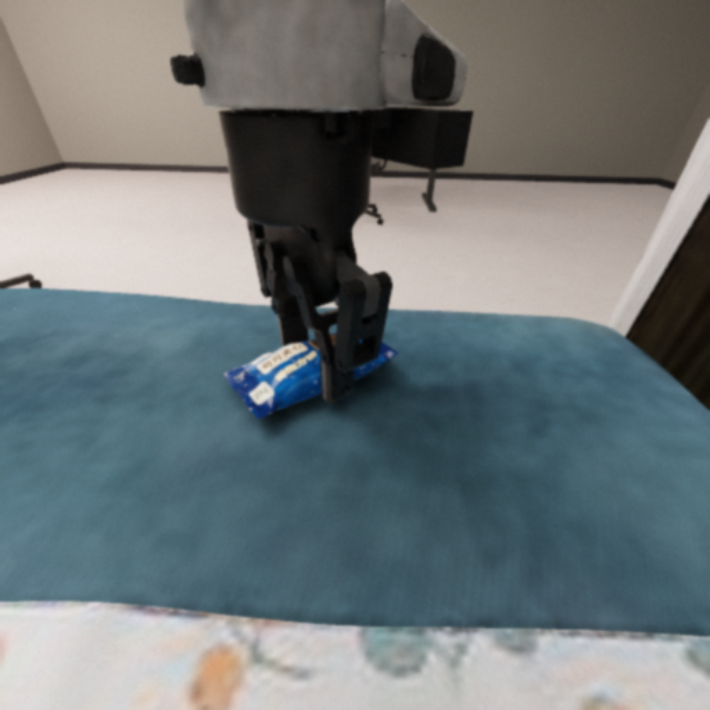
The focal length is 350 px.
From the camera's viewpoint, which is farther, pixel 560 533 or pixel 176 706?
pixel 560 533

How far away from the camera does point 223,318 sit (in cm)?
34.7

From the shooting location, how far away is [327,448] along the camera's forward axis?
222mm

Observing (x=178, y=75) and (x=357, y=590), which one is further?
(x=357, y=590)

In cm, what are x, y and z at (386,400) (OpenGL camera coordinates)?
(2.3, -3.4, -25.8)

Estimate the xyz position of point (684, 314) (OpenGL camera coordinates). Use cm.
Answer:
(40.2, 5.0, -42.2)

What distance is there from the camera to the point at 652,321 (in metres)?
0.440

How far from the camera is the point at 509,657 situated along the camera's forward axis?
0.140 meters

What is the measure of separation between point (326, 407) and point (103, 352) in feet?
0.673

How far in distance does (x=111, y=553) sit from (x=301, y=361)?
14.9 cm

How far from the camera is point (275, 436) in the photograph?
229 millimetres

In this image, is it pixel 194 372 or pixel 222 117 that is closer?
pixel 222 117

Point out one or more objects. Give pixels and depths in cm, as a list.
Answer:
- blue cookie packet (287, 387): 23.8 cm

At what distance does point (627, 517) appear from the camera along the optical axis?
189mm

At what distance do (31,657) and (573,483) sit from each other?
0.888ft

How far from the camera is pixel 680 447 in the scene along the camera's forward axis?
22.8cm

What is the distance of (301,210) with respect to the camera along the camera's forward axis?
16.4 cm
